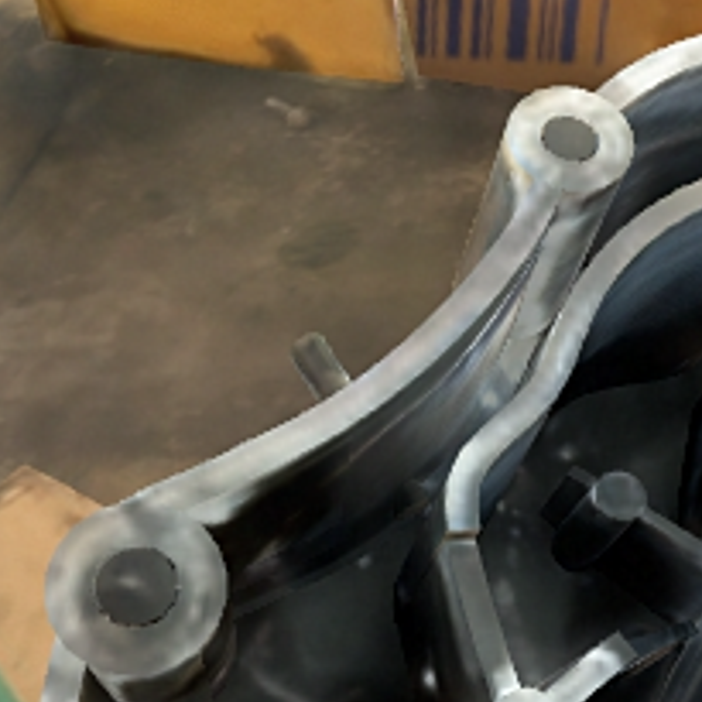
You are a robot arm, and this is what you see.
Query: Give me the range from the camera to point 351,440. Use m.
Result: 0.16
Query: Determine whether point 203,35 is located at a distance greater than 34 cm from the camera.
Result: Yes.
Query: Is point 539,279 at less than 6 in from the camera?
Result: No.
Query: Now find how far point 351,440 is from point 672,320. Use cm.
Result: 9
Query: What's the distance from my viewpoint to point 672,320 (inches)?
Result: 9
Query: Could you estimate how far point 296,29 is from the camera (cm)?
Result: 69
